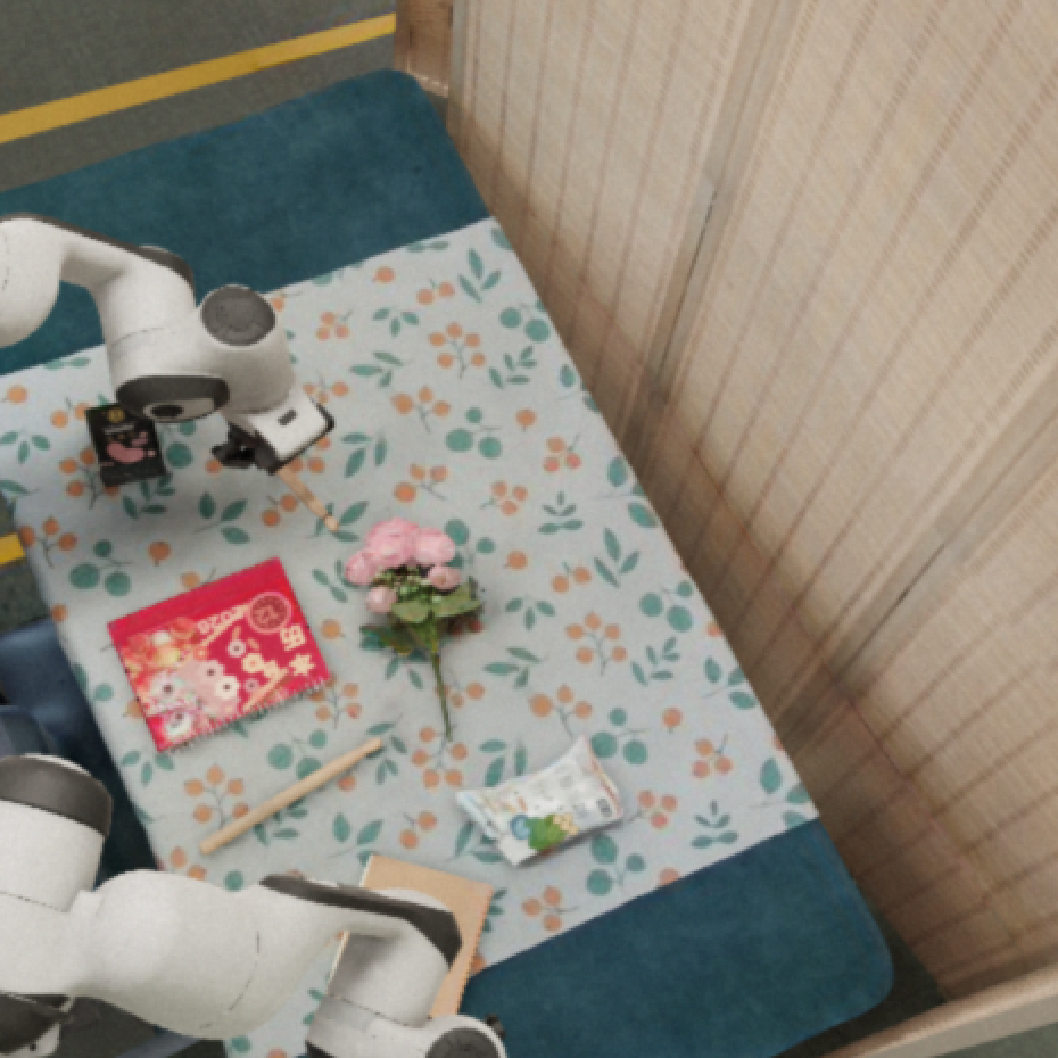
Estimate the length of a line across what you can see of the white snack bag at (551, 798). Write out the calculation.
Real size ≈ 15.8 cm
Edge pixels: (483, 832), (604, 773)
Size in the image = sqrt((604 - 483)^2 + (832 - 773)^2) = 135 px
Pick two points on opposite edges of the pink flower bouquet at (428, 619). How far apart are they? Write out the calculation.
Real size ≈ 13.3 cm
Edge pixels: (391, 650), (477, 580)
Size in the image = sqrt((477 - 391)^2 + (650 - 580)^2) = 111 px
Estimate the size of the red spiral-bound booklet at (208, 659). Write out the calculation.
Real size ≈ 21.5 cm
Edge pixels: (132, 691), (307, 619)
Size in the image = sqrt((307 - 132)^2 + (691 - 619)^2) = 189 px
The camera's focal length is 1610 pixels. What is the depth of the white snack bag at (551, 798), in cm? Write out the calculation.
Distance = focal length * real size / size in the image = 1610 * 15.8 / 135 = 188.4 cm
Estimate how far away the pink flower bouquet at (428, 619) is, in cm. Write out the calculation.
Distance = focal length * real size / size in the image = 1610 * 13.3 / 111 = 192.9 cm
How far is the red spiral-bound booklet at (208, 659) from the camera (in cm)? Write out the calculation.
Distance = focal length * real size / size in the image = 1610 * 21.5 / 189 = 183.1 cm
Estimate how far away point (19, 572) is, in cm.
267.2
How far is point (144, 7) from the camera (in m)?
3.11
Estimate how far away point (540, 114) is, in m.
2.12
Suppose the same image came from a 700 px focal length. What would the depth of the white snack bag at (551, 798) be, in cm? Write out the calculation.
Distance = focal length * real size / size in the image = 700 * 15.8 / 135 = 81.9 cm
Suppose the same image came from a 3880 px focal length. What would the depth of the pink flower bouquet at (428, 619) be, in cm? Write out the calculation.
Distance = focal length * real size / size in the image = 3880 * 13.3 / 111 = 464.9 cm
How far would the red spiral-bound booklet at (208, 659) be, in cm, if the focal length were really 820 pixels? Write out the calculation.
Distance = focal length * real size / size in the image = 820 * 21.5 / 189 = 93.3 cm
